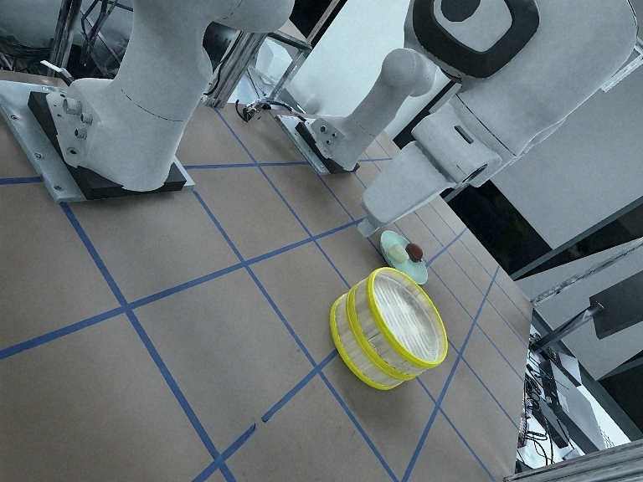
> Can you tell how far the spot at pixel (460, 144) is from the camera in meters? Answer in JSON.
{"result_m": 0.316}
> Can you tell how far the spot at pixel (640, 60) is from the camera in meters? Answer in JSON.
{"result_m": 1.399}
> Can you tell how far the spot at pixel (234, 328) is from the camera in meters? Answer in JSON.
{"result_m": 0.610}
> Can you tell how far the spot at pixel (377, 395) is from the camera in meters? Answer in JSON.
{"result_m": 0.727}
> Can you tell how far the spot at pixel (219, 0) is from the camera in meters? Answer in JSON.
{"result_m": 0.426}
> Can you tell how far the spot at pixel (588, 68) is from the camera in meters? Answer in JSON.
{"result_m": 0.295}
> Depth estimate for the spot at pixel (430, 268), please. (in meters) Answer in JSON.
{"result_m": 1.270}
